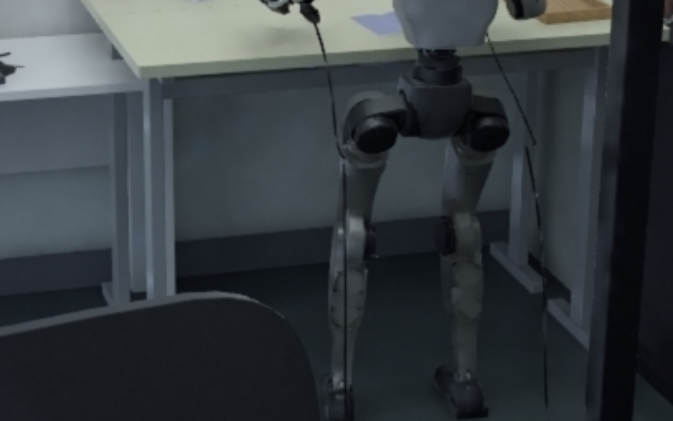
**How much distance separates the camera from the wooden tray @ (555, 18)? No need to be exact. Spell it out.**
fourteen feet

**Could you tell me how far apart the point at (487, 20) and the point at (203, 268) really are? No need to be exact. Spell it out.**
four feet

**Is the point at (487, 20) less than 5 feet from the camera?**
no

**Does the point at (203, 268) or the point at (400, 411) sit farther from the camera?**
the point at (203, 268)

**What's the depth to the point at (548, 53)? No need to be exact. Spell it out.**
fourteen feet

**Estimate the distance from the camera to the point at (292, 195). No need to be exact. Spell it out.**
sixteen feet

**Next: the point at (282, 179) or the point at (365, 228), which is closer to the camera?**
the point at (365, 228)

